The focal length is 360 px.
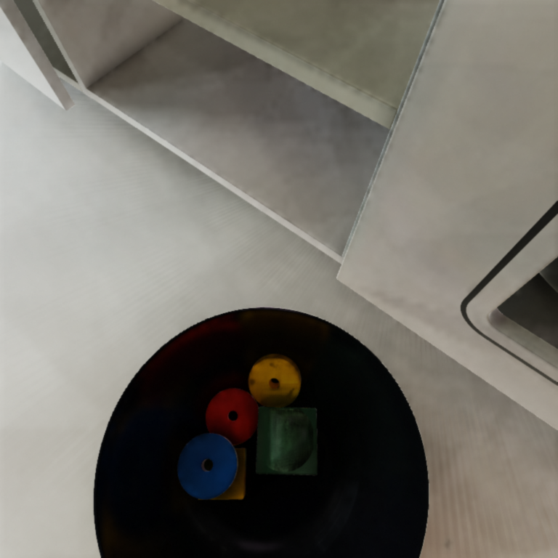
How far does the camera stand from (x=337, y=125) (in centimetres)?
27.2

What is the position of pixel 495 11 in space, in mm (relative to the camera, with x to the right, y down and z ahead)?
(47, -59, 80)

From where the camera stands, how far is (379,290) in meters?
0.21

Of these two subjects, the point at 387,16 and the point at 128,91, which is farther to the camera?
the point at 128,91

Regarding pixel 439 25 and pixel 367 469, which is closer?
pixel 439 25

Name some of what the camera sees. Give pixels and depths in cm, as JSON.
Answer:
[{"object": "blue round toy block", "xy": [224, 450], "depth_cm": 22.7}, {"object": "green toy block", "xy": [287, 443], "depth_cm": 22.4}, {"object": "yellow round toy block", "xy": [282, 368], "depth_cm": 24.8}]

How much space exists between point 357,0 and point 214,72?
17.1cm

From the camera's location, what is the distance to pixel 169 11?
30.4cm

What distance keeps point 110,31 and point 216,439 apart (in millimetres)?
303

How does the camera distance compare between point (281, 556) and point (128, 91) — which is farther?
point (128, 91)

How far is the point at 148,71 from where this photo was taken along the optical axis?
291 mm

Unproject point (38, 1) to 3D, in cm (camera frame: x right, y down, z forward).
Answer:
(-14.9, -17.3, 22.6)

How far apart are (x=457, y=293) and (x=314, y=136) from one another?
0.16 m

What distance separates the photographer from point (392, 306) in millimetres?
213

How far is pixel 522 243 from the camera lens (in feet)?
0.40

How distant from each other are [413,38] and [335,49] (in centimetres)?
3.2

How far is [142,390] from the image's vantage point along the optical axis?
0.22 metres

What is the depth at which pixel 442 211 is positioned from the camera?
133 mm
